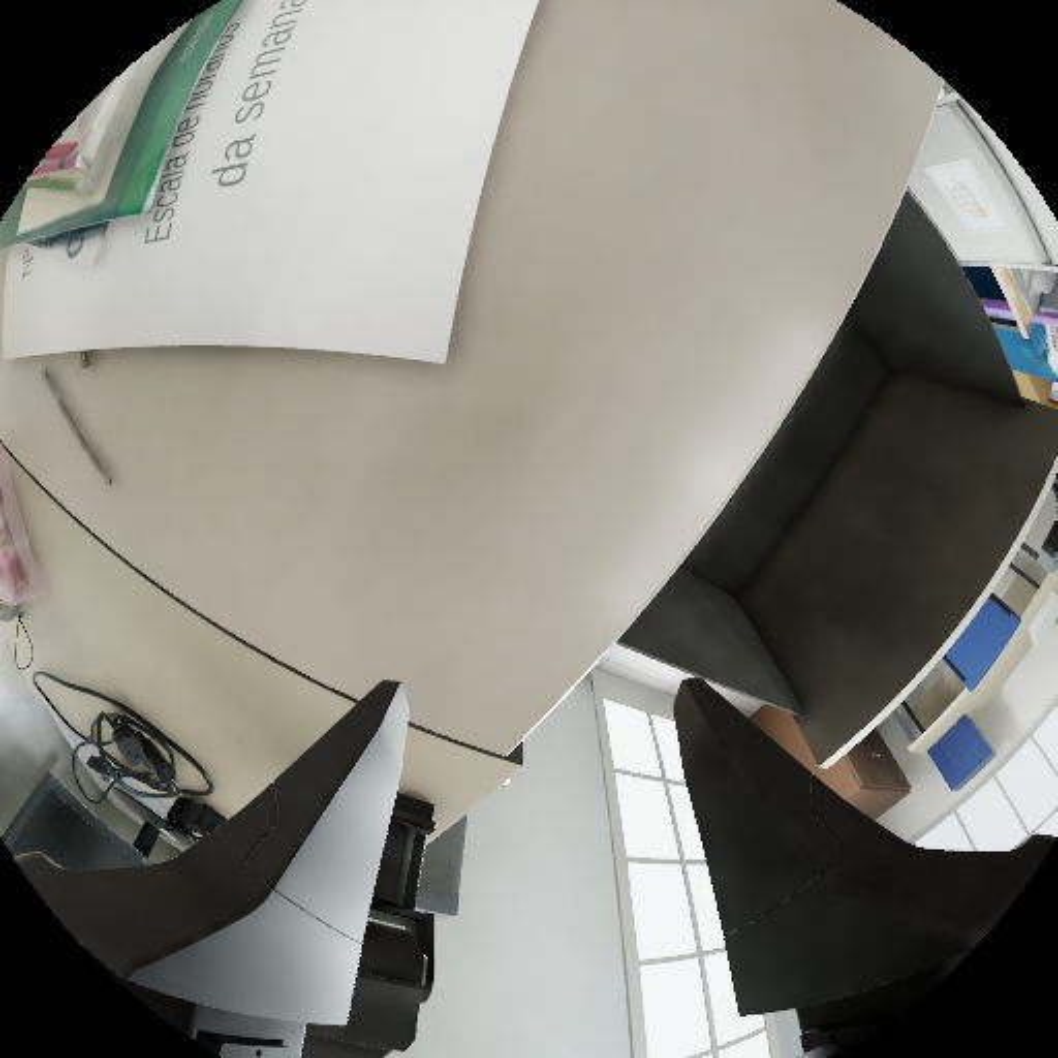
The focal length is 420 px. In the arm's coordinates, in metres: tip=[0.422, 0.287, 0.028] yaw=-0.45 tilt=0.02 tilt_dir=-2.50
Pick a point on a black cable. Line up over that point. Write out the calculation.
Black cable: pixel (168, 778)
Where the gripper would land: (539, 544)
Gap right in the image ≈ -0.294 m
Gap up in the image ≈ -0.203 m
Image right, in the arm's axes = (cos(yaw), sin(yaw)) = (cos(-0.45), sin(-0.45)) = (0.900, -0.435)
Image up, in the arm's axes = (-sin(yaw), cos(yaw)) = (0.435, 0.900)
Move = gap right × image right + gap up × image up = -0.294 × (0.900, -0.435) + (-0.203) × (0.435, 0.900) = (-0.353, -0.055) m
New position = tip + move = (0.422, 0.287) + (-0.353, -0.055) = (0.069, 0.232) m
Length of the move = √((-0.353)² + (-0.055)²) = 0.357 m
Lined up before the move (within 0.02 m)? 0.357 ≥ 0.02, so no
